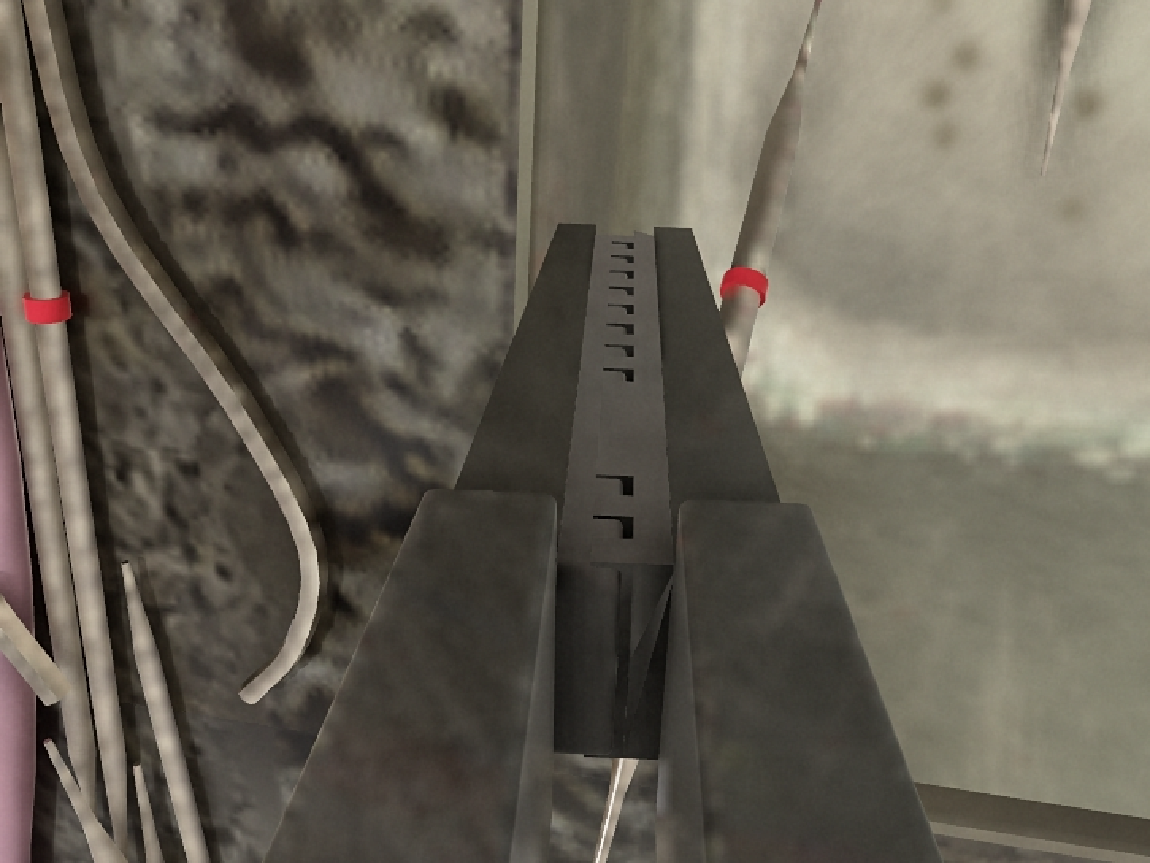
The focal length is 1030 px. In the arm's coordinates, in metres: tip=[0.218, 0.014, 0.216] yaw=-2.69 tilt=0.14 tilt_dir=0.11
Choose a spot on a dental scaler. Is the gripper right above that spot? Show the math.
Dental scaler: pixel (771, 181)
Going straight down, the gripper lands at: (707, 115)
Gap right in the image ≈ 0.014 m
Gap up in the image ≈ -0.003 m
Image right, in the arm's axes = (cos(yaw), sin(yaw)) = (cos(-2.69), sin(-2.69)) = (-0.900, -0.436)
Image up, in the arm's axes = (-sin(yaw), cos(yaw)) = (0.436, -0.900)
Move = gap right × image right + gap up × image up = 0.014 × (-0.900, -0.436) + (-0.003) × (0.436, -0.900) = (-0.014, -0.003) m
Goal = tip + move = (0.218, 0.014) + (-0.014, -0.003) = (0.204, 0.011) m
Distance to move = √((-0.014)² + (-0.003)²) = 0.014 m
Lined up (within 0.02 m)? 0.014 < 0.02, so yes
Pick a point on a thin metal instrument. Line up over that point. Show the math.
Thin metal instrument: pixel (162, 287)
Going straight down, the gripper lands at: (707, 115)
Gap right in the image ≈ -0.056 m
Gap up in the image ≈ -0.008 m
Image right, in the arm's axes = (cos(yaw), sin(yaw)) = (cos(-2.69), sin(-2.69)) = (-0.900, -0.436)
Image up, in the arm's axes = (-sin(yaw), cos(yaw)) = (0.436, -0.900)
Move = gap right × image right + gap up × image up = -0.056 × (-0.900, -0.436) + (-0.008) × (0.436, -0.900) = (0.047, 0.032) m
Goal = tip + move = (0.218, 0.014) + (0.047, 0.032) = (0.265, 0.046) m
Distance to move = √(0.047² + 0.032²) = 0.057 m
Lined up before moving (within 0.02 m)? 0.057 ≥ 0.02, so no
